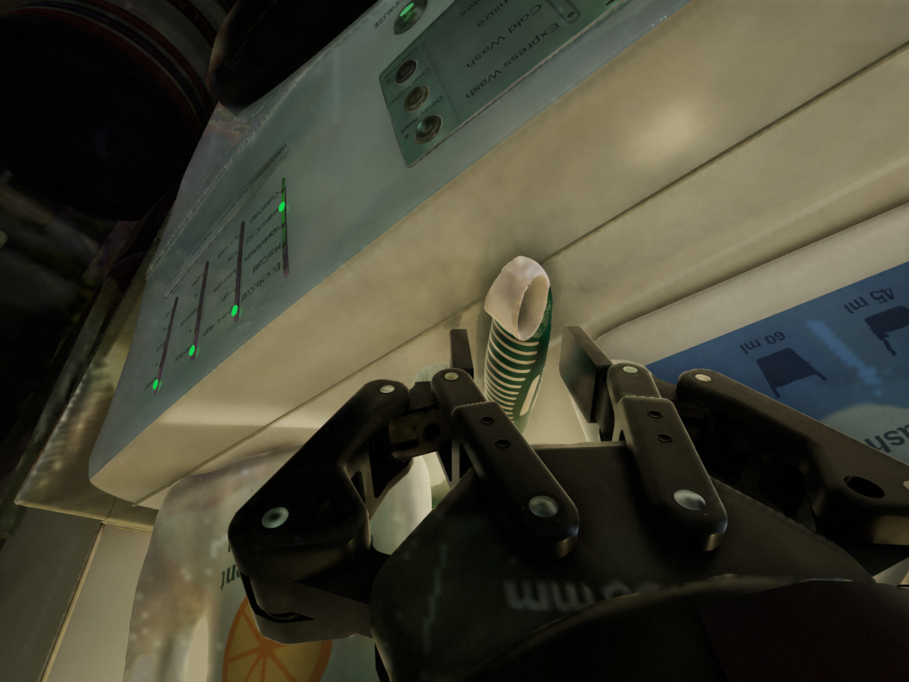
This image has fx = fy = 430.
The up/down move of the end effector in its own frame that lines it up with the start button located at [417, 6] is 0.127 metres up.
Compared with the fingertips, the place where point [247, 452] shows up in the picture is lower.
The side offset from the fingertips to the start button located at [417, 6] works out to 0.037 metres to the left.
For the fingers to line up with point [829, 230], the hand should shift 0.123 metres to the right.
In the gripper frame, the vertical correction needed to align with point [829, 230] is 0.045 metres up.
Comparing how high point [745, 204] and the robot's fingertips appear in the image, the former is higher.
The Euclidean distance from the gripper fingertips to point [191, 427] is 0.152 metres.
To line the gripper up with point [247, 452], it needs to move 0.129 metres to the left.
